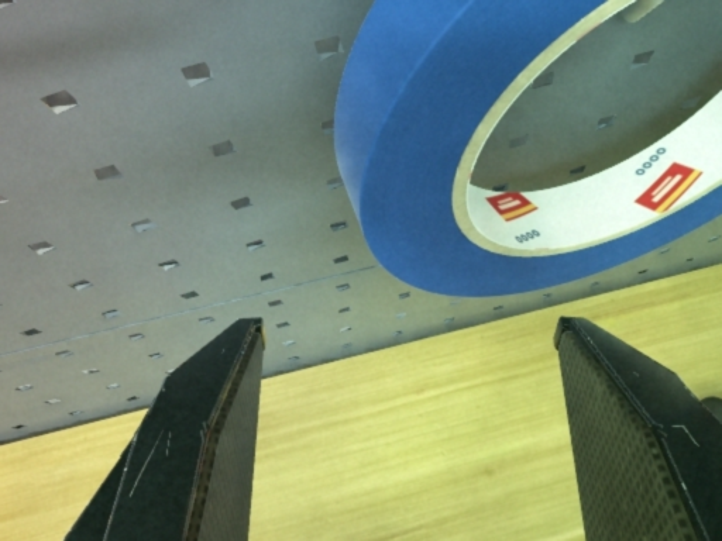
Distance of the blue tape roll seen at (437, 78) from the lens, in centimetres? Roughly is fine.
9 cm
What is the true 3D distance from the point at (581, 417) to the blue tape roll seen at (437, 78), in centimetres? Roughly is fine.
5 cm
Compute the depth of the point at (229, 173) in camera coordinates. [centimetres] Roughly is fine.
15 cm
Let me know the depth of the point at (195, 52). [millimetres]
113 mm
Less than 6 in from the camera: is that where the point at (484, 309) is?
nope
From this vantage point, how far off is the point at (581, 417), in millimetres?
88 mm
